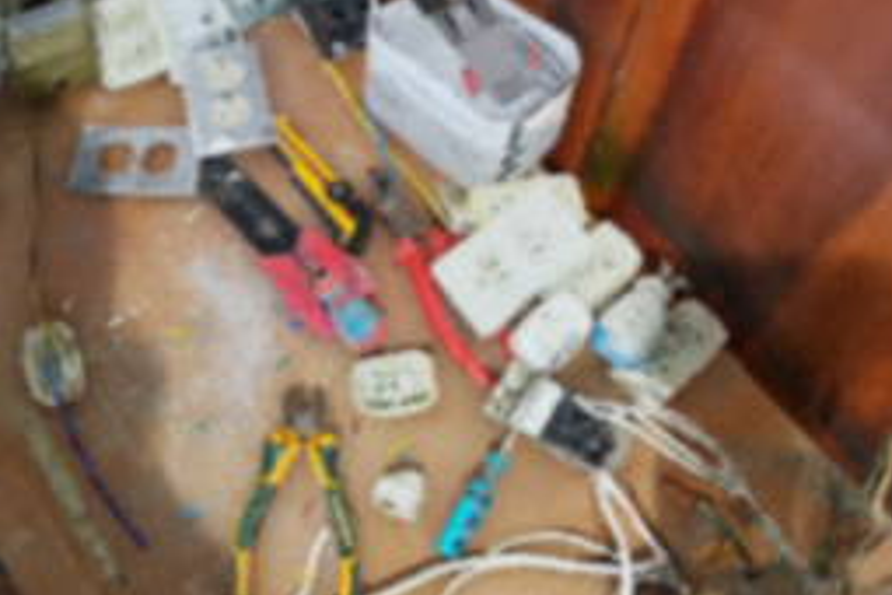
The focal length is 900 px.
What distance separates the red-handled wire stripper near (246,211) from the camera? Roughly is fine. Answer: 72 centimetres.
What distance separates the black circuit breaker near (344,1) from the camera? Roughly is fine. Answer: 78 centimetres.
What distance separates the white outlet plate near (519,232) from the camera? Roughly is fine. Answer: 69 centimetres.
